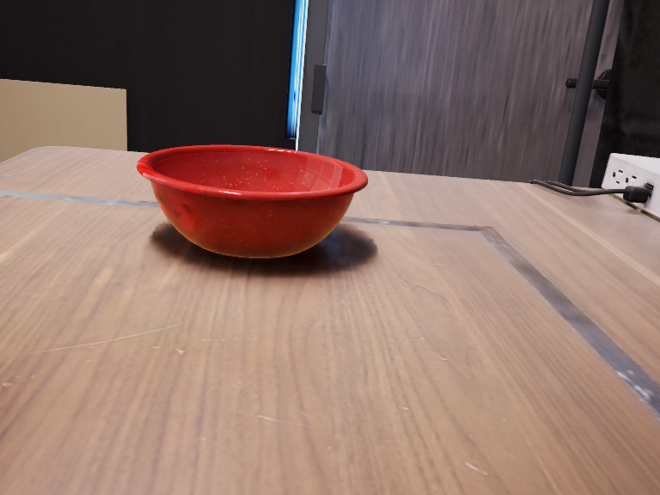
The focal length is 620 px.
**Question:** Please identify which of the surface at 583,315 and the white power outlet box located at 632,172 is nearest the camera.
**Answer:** surface at 583,315

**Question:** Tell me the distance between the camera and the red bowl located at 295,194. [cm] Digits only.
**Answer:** 37.7

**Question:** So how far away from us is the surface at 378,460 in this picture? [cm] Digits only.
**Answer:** 23.2

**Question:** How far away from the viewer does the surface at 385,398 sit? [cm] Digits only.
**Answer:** 27.2

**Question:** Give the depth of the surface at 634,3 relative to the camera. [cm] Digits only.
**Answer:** 79.0

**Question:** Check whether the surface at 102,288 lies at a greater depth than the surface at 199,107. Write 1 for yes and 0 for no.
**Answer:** 0

